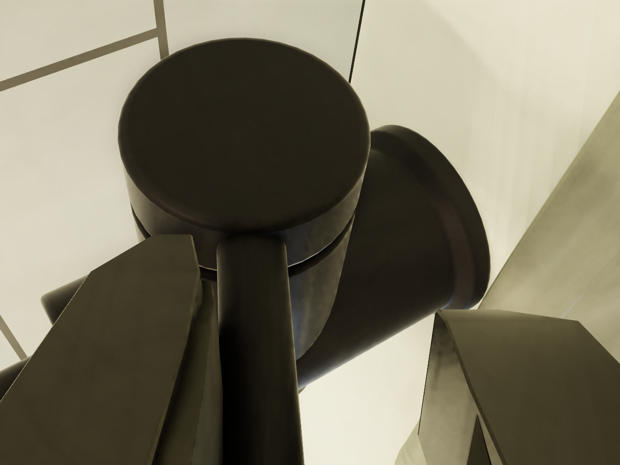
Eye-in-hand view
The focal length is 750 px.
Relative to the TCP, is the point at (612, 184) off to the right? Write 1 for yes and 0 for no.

1

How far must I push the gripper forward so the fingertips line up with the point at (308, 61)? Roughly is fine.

roughly 1 in

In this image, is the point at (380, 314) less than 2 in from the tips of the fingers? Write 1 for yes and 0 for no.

1

